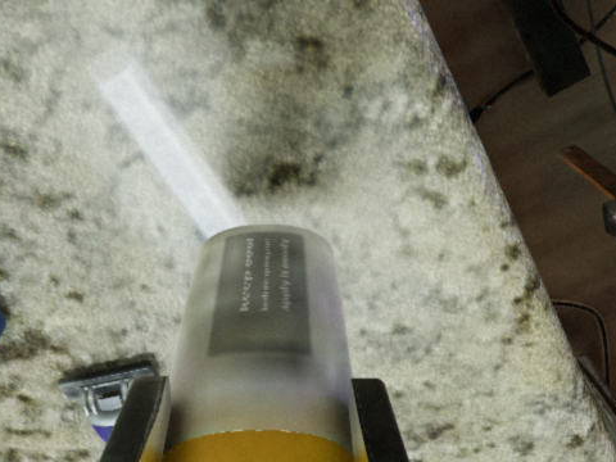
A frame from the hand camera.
The picture puts the small bottle near x=263, y=324 at a depth of 152 millimeters.
The picture puts the point at x=421, y=100 at a depth of 215 millimeters.
The picture puts the point at x=30, y=353 at a depth of 258 millimeters.
